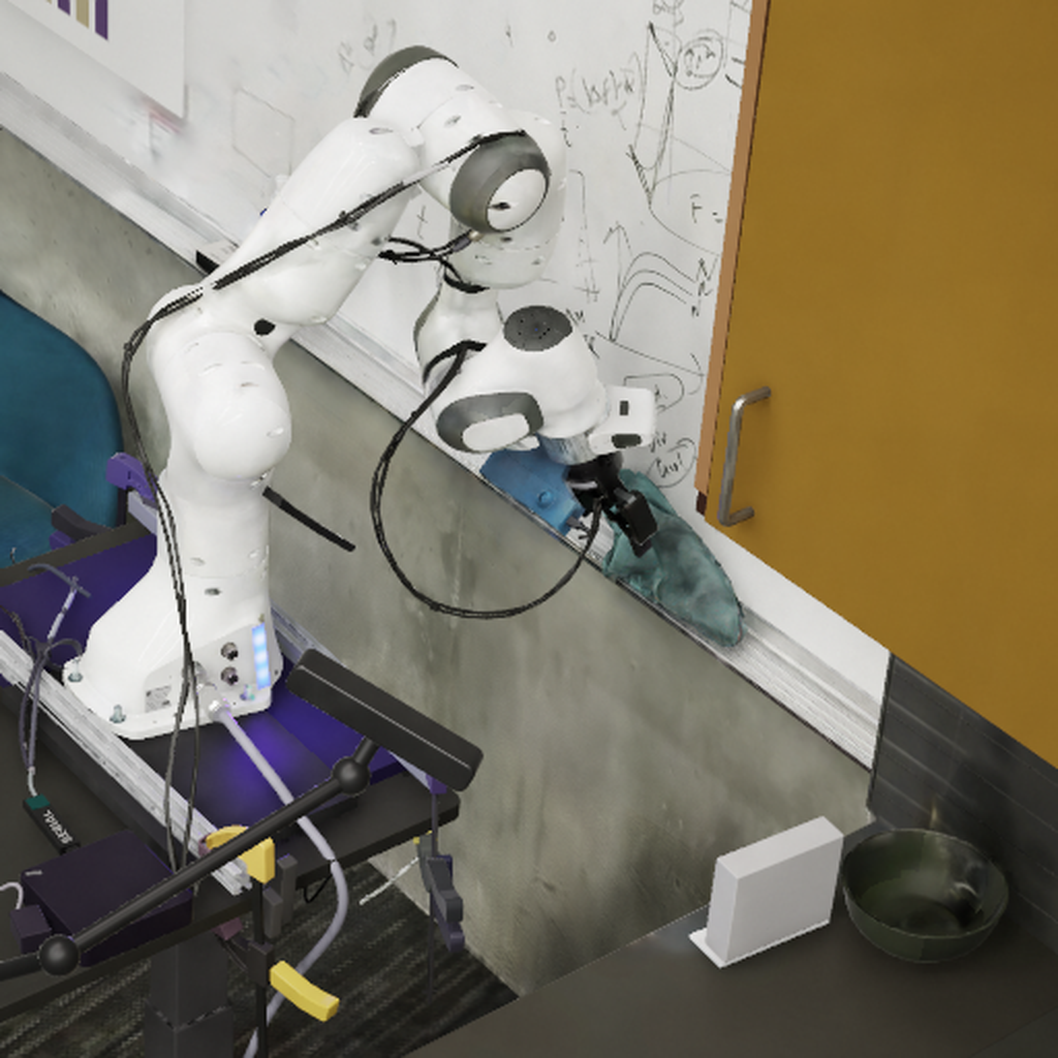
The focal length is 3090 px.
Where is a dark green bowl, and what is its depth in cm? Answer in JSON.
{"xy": [939, 879], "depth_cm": 306.0}
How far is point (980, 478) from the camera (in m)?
2.396
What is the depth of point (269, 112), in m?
3.922
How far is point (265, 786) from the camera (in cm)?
299.6
